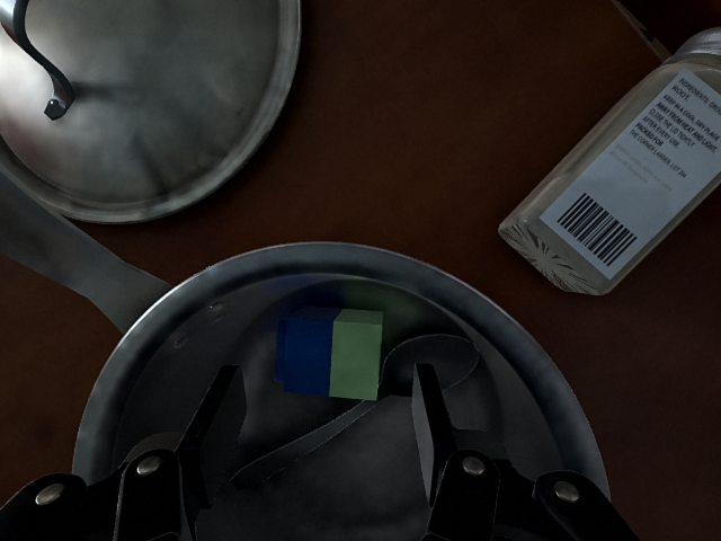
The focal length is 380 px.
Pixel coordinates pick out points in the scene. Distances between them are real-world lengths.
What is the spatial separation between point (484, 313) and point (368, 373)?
0.07 meters

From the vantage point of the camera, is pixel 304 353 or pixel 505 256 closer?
pixel 304 353

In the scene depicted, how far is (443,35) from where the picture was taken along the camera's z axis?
0.18 m

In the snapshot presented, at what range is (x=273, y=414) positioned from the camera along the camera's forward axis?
19.2 centimetres

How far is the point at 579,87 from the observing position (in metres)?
0.18

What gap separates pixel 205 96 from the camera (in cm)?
18.7

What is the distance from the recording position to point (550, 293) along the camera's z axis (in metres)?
0.18

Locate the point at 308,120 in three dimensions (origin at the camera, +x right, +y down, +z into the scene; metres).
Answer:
(-0.027, -0.076, 0.193)

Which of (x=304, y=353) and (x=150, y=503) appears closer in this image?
(x=150, y=503)

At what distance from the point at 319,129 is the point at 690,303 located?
7.52 inches

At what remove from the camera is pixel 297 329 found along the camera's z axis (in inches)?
6.08

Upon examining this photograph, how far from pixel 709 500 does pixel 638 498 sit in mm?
29

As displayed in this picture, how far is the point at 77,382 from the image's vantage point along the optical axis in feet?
0.69

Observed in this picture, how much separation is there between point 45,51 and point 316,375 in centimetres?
21.6

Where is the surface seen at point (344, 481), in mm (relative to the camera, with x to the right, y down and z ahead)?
(-8, 104, 187)

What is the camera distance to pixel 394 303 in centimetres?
18.1

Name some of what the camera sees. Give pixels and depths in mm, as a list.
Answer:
- dark spoon (451, 371): 173 mm
- spice bottle (633, 204): 133 mm

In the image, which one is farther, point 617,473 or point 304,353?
point 617,473
